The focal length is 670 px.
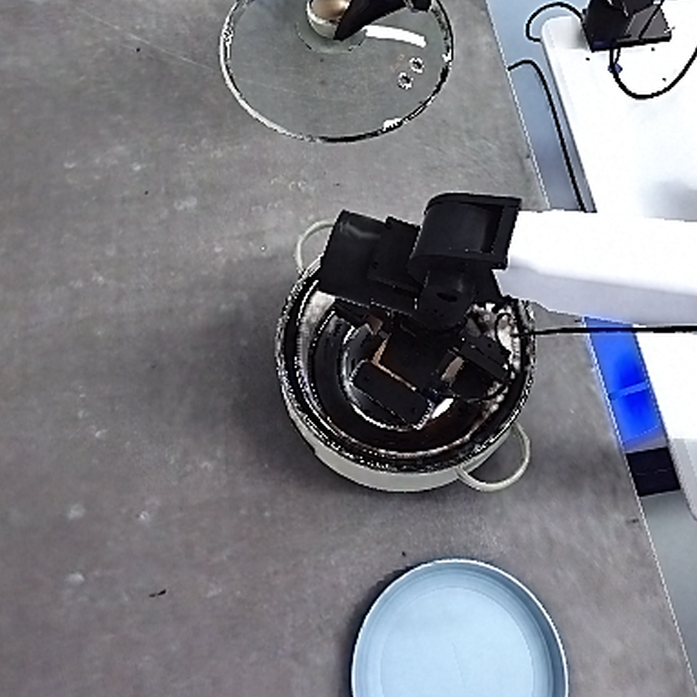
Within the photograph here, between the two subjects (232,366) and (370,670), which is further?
(232,366)

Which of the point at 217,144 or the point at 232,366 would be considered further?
the point at 217,144

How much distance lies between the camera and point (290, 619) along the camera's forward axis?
0.676 meters

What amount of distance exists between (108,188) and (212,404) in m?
0.308

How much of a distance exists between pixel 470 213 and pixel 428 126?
49.1 cm

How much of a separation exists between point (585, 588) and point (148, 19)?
2.908 feet

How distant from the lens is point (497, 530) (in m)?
0.693

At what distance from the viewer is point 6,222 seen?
2.660 ft

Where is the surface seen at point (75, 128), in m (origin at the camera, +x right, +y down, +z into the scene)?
(-0.348, -0.283, 0.848)

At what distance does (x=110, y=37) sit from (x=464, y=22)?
48.5 centimetres

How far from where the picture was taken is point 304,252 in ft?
2.587

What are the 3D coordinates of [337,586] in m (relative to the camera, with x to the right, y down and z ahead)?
(-0.010, 0.232, 0.683)

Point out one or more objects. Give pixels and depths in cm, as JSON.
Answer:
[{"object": "blue plate", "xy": [483, 654], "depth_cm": 65.7}]

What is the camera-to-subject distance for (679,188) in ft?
2.591

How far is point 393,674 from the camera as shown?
25.80 inches

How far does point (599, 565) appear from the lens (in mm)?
680

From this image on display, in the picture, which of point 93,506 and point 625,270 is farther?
point 93,506

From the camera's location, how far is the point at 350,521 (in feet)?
2.297
